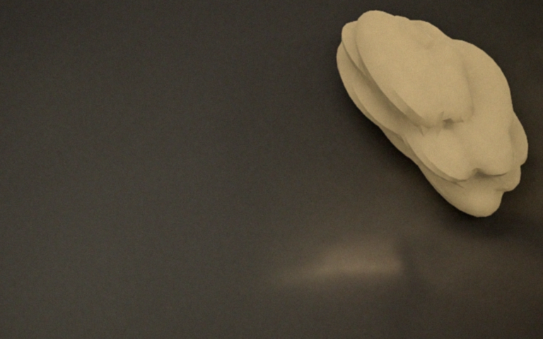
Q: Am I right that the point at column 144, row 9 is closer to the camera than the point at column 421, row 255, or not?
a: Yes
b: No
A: b
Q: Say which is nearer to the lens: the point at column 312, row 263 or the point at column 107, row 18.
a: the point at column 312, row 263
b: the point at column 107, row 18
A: a
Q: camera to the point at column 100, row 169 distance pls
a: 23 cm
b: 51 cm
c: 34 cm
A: c
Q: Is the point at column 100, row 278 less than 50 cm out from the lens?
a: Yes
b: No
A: a
